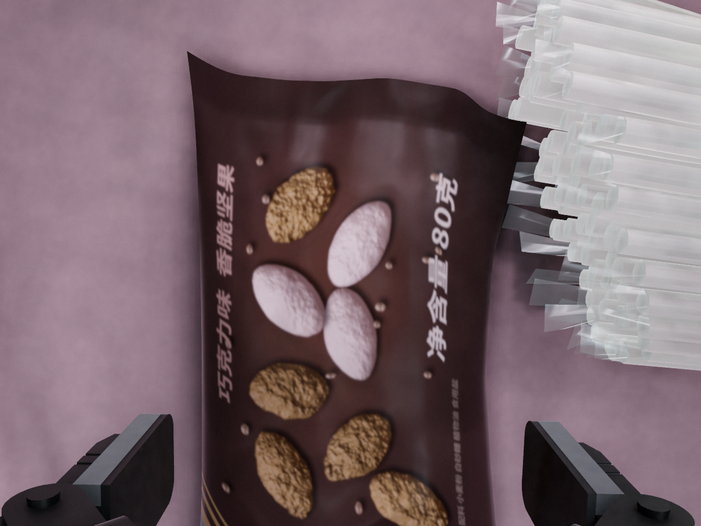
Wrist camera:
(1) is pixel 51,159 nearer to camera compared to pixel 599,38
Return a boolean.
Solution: false
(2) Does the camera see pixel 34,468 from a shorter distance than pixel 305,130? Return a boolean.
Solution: false
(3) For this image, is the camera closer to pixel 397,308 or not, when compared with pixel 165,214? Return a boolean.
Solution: true
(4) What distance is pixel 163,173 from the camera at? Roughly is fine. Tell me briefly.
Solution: Approximately 7 inches.
